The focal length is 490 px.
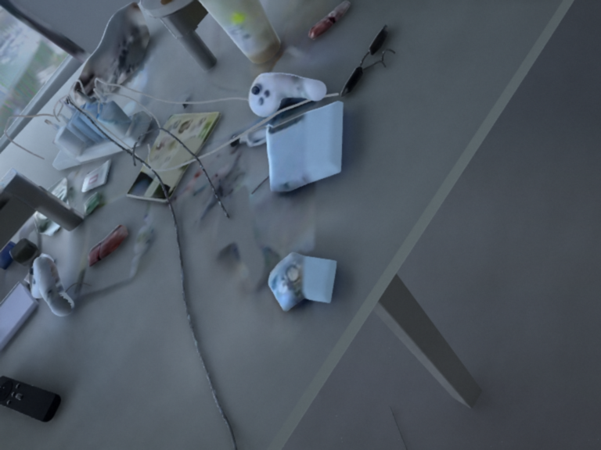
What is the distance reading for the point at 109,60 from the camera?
118.1cm

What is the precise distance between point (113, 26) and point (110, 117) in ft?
1.475

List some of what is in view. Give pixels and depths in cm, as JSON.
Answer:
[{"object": "white controller", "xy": [288, 86], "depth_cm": 74.2}, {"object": "black remote control", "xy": [29, 401], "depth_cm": 66.5}]

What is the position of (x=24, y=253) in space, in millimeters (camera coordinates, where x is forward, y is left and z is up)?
(885, 503, -52)

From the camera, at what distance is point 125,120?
91.7cm

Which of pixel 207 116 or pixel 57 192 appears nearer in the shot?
pixel 207 116

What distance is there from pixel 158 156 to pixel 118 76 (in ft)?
1.316

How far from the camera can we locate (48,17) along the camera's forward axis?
1698 mm

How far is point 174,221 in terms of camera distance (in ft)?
2.432

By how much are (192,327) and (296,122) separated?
0.317 meters

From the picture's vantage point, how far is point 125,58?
1161mm

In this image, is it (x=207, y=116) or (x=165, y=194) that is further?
(x=207, y=116)

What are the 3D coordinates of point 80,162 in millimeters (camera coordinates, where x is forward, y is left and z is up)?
(1009, 456, 131)

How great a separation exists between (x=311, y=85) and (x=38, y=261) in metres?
0.518

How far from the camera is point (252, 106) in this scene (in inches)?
30.34

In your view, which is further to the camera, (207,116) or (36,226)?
(36,226)

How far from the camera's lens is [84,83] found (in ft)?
3.884

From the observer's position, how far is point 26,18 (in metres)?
1.642
